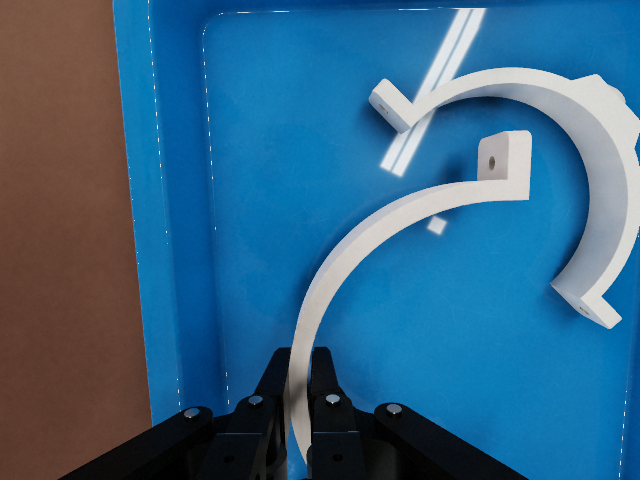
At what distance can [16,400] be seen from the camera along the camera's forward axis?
7.99 inches

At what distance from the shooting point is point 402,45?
0.564 ft

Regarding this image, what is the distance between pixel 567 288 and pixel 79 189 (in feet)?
0.799

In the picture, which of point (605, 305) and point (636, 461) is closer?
point (605, 305)

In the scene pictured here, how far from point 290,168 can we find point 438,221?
0.078m

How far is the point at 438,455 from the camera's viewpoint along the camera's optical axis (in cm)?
9.3

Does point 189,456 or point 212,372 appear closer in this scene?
point 189,456

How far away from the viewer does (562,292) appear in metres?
0.179

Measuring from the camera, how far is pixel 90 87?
18.0cm

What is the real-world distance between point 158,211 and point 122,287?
6.4cm

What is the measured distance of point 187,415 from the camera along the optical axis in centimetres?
10.9

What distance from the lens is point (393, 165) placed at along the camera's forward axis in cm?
17.9

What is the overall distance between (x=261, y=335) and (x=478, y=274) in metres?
0.115

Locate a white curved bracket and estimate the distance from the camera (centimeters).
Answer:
[510, 159], 13.2 centimeters

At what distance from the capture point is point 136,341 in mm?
197

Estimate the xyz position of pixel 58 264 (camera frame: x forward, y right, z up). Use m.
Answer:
(0.192, -0.136, -0.013)

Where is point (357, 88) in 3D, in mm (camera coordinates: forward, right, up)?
(175, 18, 72)

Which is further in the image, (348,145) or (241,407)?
(348,145)
